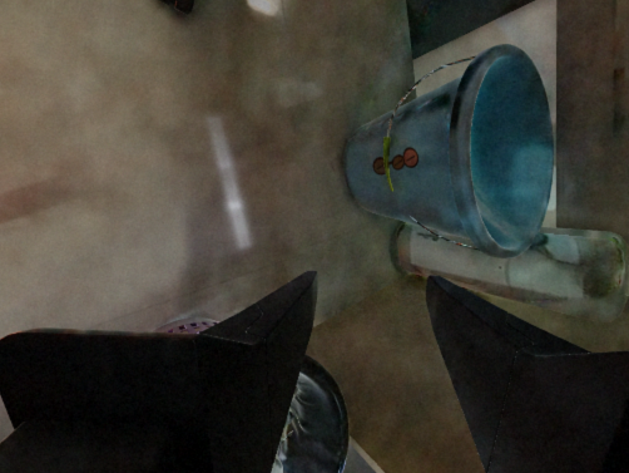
Q1. Could you figure out which of the point at (x=524, y=121) and the point at (x=297, y=446) is farther away? Answer in a sentence.
A1. That would be the point at (x=524, y=121).

Q2. how far apart the blue bucket @ (x=476, y=119) and the point at (x=513, y=57)
No need to be exact. Tell me briefly.
A2. Approximately 17 centimetres.

Q3. For this image, is the camera closer to the point at (x=476, y=415) or not, when compared with the blue bucket @ (x=476, y=119)? (Y/N)
A3. Y

